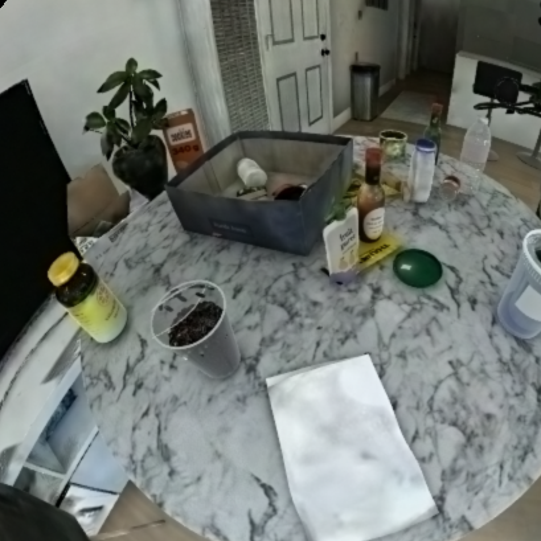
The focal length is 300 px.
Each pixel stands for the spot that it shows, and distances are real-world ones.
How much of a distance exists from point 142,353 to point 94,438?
1.854 feet

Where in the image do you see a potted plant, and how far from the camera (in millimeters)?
(142, 172), 835 millimeters

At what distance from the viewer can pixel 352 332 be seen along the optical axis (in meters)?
0.405

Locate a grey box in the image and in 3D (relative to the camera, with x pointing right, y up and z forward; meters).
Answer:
(331, 168), at (0.103, 0.183, 0.507)

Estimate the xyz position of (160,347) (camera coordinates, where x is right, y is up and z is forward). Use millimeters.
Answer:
(-179, -118, 450)

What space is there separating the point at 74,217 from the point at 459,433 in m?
1.022

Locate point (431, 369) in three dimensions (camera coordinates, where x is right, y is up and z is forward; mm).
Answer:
(210, -132, 339)

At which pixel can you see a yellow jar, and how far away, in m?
(91,294), 0.411 m

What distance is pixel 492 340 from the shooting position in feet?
1.119

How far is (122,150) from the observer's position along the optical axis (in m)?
0.863

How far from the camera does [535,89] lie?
18.2 cm

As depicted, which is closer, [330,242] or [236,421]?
[236,421]

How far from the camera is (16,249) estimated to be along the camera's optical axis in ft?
2.119

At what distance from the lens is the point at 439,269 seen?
17.71 inches

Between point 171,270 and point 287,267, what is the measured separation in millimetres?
232

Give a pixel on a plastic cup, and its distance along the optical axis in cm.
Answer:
(529, 312), 29.0 cm

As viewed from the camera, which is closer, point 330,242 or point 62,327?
point 330,242

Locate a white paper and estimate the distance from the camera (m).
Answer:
(330,475), 0.277 m

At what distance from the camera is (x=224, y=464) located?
0.311 m

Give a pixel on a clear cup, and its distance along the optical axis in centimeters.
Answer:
[195, 339], 33.7 centimeters

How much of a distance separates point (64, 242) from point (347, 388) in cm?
88.4

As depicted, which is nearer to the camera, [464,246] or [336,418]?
[336,418]

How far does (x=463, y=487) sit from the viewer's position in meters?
0.224
